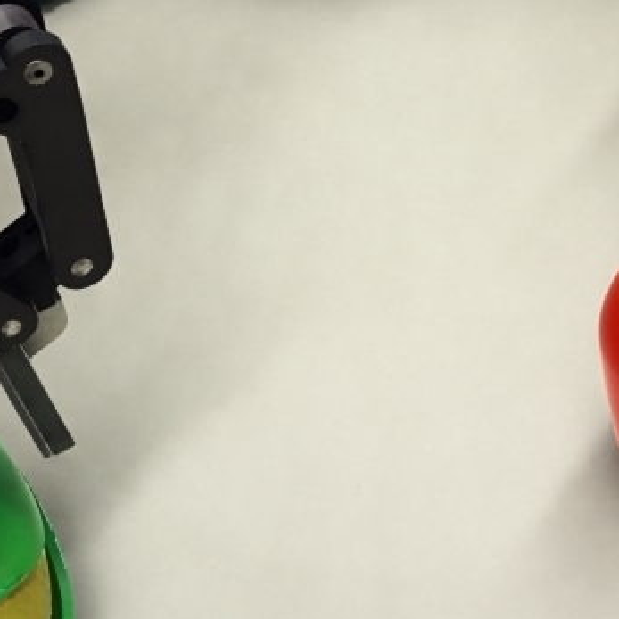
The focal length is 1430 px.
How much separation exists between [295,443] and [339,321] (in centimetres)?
4.1

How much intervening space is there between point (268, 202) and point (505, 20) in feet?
0.348

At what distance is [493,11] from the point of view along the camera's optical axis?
1.560 ft

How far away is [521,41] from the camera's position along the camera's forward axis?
0.460 m

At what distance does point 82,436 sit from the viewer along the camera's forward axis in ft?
1.282

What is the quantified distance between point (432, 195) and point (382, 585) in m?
0.130

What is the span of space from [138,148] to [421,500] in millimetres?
178

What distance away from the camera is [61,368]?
1.346ft

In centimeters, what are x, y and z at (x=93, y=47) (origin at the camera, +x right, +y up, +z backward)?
(-7.8, 9.5, -52.0)

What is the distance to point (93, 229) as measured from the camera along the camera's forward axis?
0.984 feet

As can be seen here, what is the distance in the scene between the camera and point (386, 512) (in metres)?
0.348

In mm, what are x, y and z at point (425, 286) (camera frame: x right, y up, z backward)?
(32, 6, -396)

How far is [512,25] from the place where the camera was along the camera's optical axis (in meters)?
0.467

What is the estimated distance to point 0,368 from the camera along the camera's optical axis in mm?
315

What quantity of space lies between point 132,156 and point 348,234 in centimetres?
9.0

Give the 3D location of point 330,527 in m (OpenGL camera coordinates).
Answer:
(0.005, -0.052, -0.350)

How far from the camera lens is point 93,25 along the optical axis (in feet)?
1.738

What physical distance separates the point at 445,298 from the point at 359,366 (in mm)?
31
